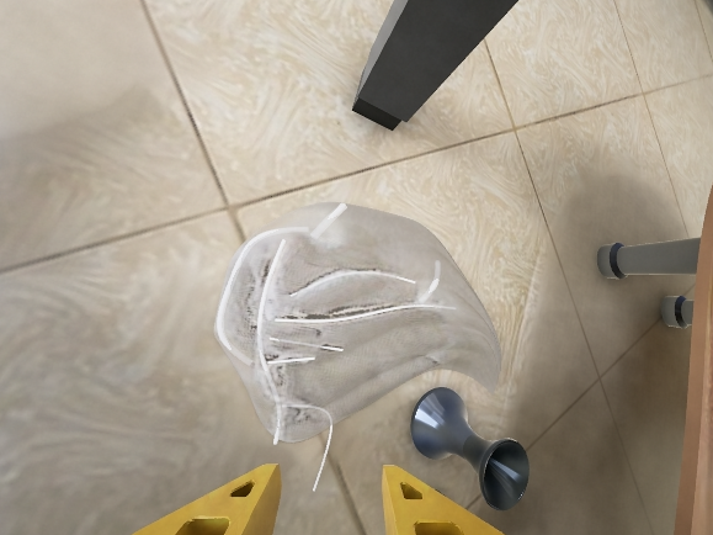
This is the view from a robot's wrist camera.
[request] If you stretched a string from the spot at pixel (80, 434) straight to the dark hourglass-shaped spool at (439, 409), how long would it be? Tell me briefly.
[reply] About 21.7 cm.
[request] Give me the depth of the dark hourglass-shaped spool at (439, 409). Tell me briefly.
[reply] Estimated at 20.0 cm.
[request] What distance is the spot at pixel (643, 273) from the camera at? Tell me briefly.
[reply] 27.4 cm or so.
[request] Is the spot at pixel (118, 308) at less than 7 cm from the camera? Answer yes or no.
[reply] No.
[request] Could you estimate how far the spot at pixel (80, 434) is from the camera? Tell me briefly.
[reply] Its depth is about 13.7 cm.
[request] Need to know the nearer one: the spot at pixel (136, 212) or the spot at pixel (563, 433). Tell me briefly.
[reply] That would be the spot at pixel (136, 212).
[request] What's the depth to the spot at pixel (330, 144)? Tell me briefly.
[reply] Its depth is about 19.2 cm.
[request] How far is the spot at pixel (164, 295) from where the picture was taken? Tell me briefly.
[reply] Around 15.2 cm.
